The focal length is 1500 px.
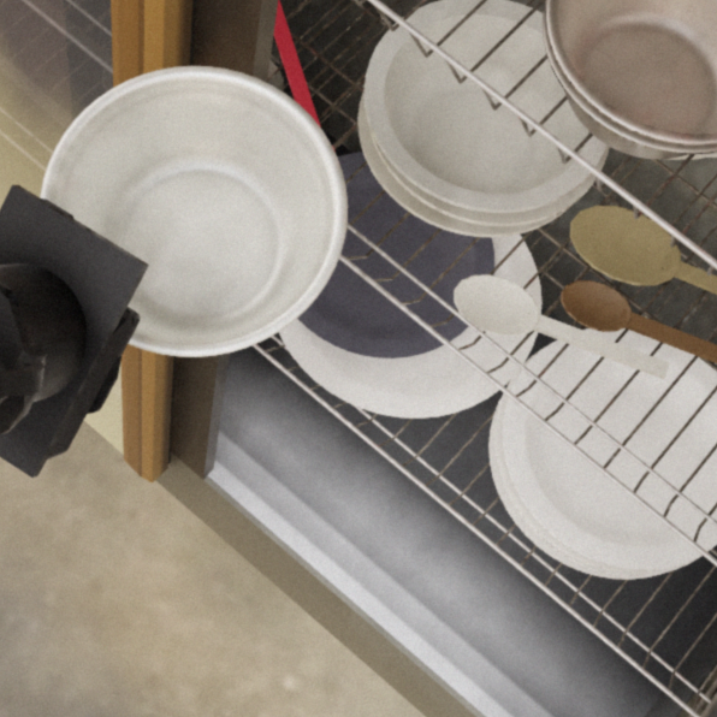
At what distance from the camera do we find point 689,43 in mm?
900

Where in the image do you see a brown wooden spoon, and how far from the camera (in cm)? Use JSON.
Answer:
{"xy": [586, 306], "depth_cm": 112.4}

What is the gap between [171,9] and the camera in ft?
2.793

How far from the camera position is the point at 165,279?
76.2 centimetres

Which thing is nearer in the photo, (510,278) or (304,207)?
(304,207)

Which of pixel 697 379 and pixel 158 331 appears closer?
pixel 158 331

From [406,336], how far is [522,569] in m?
0.233

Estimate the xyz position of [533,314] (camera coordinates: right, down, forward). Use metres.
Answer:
(0.129, -0.032, 1.109)

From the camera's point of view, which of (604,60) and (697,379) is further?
(697,379)

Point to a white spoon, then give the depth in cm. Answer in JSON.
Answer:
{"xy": [505, 309], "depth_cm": 111.4}

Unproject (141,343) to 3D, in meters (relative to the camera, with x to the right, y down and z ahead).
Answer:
(-0.102, -0.007, 0.699)

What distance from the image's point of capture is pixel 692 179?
1379 millimetres

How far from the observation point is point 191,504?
1.675 m

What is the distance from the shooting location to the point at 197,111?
75.3cm

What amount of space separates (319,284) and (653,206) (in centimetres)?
80.2

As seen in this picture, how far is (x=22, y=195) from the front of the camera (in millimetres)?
606

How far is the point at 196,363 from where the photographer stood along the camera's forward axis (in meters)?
1.329

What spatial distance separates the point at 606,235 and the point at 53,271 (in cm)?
63.0

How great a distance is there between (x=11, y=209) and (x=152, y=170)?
0.174 metres
